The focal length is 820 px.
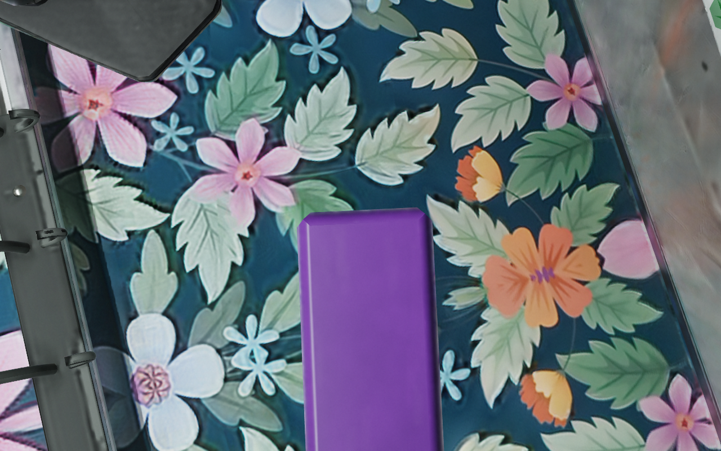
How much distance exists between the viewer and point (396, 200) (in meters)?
0.569

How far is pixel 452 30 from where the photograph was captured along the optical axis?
60.0cm

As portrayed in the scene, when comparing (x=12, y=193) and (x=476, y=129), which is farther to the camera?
(x=476, y=129)

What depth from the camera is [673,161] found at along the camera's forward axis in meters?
0.506

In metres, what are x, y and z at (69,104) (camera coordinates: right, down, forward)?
(-0.195, -0.081, 0.548)

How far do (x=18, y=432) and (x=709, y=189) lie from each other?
1.442ft

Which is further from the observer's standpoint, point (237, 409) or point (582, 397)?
point (582, 397)

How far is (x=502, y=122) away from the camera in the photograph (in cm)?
59.1

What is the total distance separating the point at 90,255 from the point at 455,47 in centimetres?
29.4

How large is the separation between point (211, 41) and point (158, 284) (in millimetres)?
174

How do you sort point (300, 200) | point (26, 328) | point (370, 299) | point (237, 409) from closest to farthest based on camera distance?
point (370, 299), point (26, 328), point (237, 409), point (300, 200)

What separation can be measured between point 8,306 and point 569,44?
0.430 m

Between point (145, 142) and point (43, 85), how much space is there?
0.252 ft

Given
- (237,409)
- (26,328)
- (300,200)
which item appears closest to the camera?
(26,328)

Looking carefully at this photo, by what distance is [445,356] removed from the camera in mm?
553

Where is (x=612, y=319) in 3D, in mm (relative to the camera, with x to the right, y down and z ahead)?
(176, 66, 573)

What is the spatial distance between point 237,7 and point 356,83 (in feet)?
0.327

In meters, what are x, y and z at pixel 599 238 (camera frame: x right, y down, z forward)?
(0.170, 0.009, 0.583)

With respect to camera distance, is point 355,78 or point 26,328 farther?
point 355,78

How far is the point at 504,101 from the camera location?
594 mm

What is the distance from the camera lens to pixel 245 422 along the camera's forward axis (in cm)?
52.5

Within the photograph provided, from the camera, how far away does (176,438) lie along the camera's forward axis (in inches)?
20.33

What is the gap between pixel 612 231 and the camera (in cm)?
58.5
